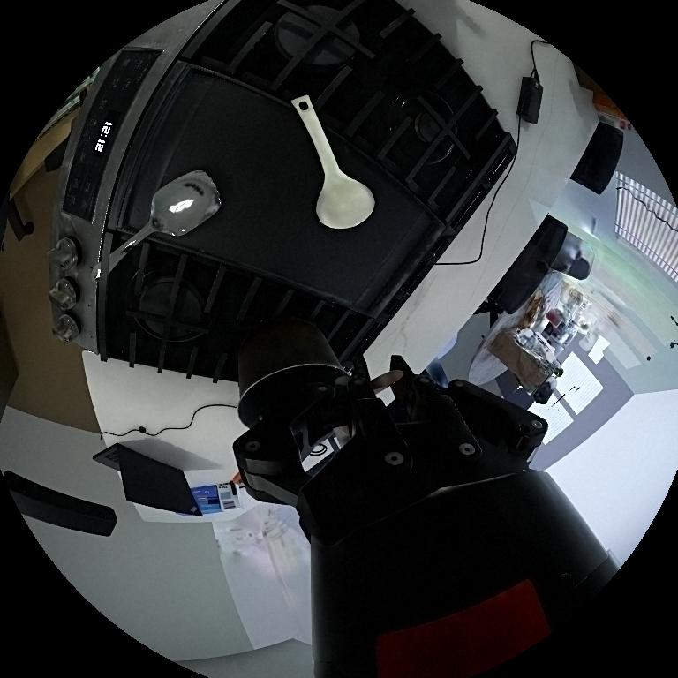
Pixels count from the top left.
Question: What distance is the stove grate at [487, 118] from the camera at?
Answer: Roughly 264 mm from the viewpoint.

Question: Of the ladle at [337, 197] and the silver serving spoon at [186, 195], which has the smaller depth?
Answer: The silver serving spoon is nearer.

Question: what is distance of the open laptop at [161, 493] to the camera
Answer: Somewhere near 523 mm.

